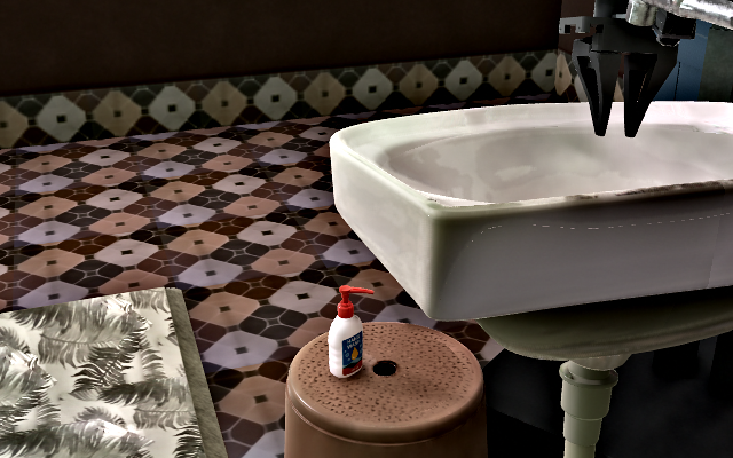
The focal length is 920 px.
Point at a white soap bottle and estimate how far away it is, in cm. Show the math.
Pixel: (344, 331)
Edge pixels: (328, 346), (363, 346)
Apparent span = 363 - 328 = 35 px
Actual span ≈ 5.3 cm
Distance from the camera = focal length * actual span / apparent span = 920 * 5.3 / 35 = 139.3 cm
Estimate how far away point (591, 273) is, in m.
0.622
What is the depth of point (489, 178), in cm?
84.8
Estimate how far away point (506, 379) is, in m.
1.517
